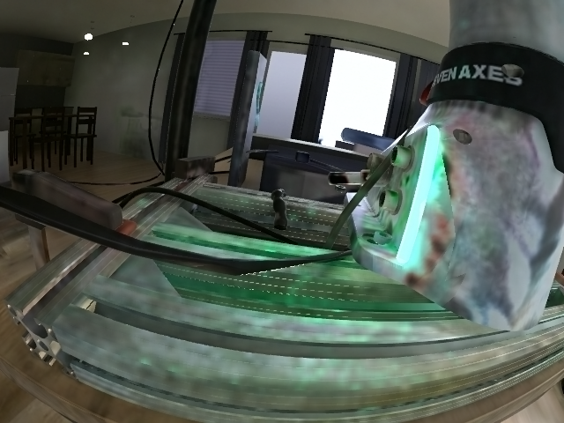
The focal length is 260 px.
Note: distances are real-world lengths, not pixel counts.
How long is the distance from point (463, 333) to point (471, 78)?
0.432 feet

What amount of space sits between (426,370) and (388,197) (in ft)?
0.35

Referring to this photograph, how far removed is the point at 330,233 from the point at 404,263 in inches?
3.10

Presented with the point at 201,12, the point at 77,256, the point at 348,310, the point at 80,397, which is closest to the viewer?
the point at 80,397

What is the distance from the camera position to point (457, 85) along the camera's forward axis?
0.10 meters

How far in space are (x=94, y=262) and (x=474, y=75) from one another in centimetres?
21.6

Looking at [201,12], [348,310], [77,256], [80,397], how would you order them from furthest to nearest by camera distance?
1. [201,12]
2. [348,310]
3. [77,256]
4. [80,397]

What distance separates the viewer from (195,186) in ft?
0.84

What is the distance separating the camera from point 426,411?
3.19 inches

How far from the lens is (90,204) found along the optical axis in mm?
119

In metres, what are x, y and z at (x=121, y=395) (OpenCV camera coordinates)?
(-0.065, 0.074, 0.070)

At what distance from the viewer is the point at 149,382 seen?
65mm

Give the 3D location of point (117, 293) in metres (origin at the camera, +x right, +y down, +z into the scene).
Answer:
(-0.068, 0.034, 0.086)

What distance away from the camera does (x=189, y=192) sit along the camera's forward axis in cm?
23.3

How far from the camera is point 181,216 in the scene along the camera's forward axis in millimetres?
184

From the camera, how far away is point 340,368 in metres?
0.08

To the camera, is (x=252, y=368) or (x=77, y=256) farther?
(x=77, y=256)

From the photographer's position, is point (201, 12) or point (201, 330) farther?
point (201, 12)

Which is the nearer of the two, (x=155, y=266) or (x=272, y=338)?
(x=272, y=338)

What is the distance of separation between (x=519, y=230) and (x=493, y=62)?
0.275 ft

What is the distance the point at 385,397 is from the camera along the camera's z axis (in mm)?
71

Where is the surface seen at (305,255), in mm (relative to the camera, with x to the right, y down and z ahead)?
(15, 27, 159)

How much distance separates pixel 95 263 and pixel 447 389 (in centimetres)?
17.3
